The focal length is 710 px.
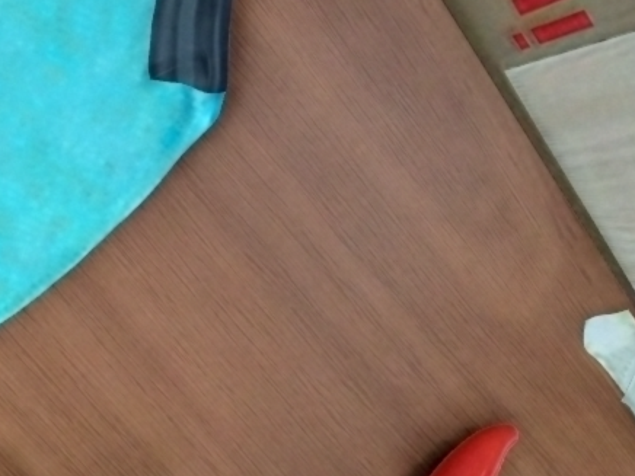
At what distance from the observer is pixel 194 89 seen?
0.199 metres

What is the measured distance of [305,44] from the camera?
0.216 metres

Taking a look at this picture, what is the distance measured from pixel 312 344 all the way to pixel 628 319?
0.117 metres

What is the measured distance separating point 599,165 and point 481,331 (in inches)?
2.61

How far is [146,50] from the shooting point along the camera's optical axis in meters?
0.199

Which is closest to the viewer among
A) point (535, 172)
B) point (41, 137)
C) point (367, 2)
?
point (41, 137)

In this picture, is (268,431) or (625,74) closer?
(625,74)

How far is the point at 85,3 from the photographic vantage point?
194mm

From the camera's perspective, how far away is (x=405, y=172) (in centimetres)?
22.9

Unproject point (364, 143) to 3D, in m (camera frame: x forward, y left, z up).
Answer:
(0.224, -0.015, 0.030)

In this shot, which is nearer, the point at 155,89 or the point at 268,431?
the point at 155,89

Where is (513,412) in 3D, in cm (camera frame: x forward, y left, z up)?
(24.8, -6.8, -6.0)

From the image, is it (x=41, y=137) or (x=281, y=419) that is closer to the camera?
(x=41, y=137)

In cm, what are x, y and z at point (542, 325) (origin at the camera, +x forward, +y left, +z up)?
(24.9, -7.8, -3.0)

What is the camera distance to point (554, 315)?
25.0 cm

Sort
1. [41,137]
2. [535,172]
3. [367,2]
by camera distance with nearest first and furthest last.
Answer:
[41,137] < [367,2] < [535,172]

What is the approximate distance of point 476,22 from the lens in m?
0.228

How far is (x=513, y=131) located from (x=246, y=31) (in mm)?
95

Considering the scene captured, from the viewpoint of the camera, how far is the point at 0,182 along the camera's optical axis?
192mm

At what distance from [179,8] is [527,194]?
0.425 feet

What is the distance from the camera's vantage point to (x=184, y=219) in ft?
0.686

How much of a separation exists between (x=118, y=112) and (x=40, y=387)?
3.18 inches

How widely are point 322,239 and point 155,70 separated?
71mm
